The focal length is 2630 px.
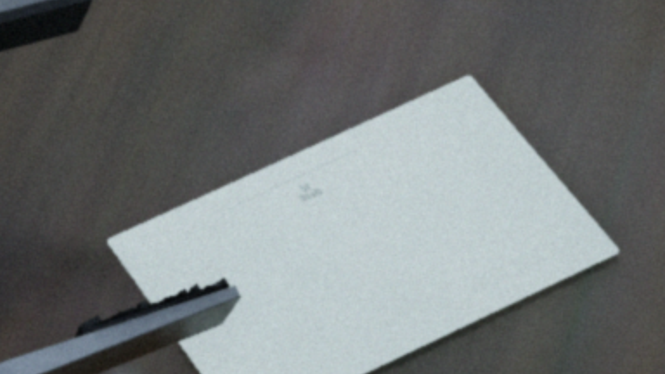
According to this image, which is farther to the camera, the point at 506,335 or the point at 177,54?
the point at 177,54

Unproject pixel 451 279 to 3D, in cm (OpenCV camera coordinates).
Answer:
(3.9, 3.0, 85.8)

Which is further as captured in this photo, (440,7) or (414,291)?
(440,7)

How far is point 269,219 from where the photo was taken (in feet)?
2.874

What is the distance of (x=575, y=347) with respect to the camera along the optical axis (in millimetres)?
844

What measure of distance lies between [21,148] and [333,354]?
0.459 feet

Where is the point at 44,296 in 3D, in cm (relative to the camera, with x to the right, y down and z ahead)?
(-9.4, 3.6, 85.7)

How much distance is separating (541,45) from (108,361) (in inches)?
10.04

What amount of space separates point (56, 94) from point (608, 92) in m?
0.193

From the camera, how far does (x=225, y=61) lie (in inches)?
36.46

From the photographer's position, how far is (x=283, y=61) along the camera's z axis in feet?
3.039

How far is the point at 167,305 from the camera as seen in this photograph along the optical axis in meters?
0.742

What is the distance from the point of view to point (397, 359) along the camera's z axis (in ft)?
2.759

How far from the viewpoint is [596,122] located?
2.979 feet

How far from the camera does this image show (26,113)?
0.910 m

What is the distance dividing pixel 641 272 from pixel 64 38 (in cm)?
22.3

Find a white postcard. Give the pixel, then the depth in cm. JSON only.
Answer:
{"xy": [324, 286], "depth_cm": 85.6}
